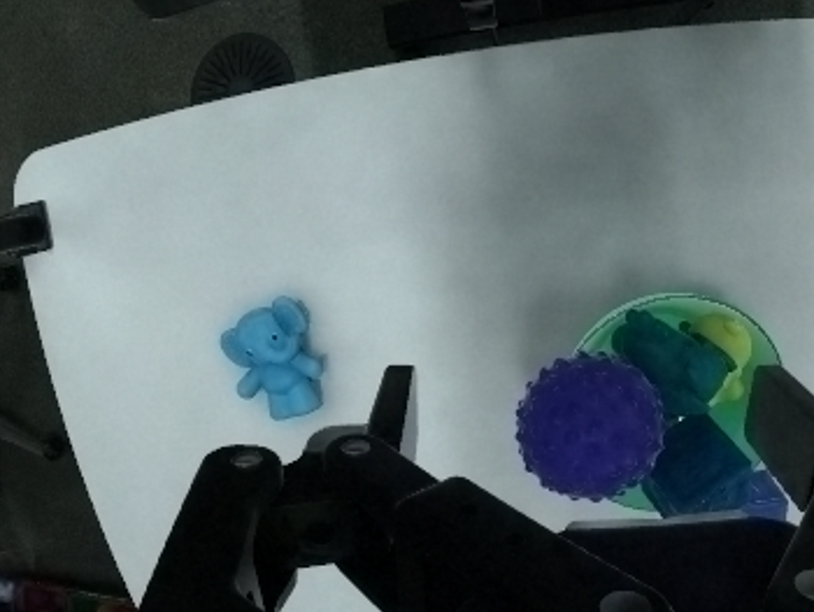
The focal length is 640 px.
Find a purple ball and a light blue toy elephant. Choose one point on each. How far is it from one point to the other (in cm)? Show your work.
Purple ball: at (608, 431), depth ≈ 30.8 cm
Light blue toy elephant: at (289, 394), depth ≈ 46.6 cm
Offset across the image ≈ 21.1 cm
Depth offset = 46.6 − 30.8 = 15.8 cm
Total distance = √(offset across the image² + depth offset²) = √(21.1² + 15.8²) = 26.4 cm
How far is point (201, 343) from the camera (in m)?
0.49
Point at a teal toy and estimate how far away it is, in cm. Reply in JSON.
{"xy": [694, 361], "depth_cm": 34.9}
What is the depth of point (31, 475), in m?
1.29
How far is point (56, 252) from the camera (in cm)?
49.2
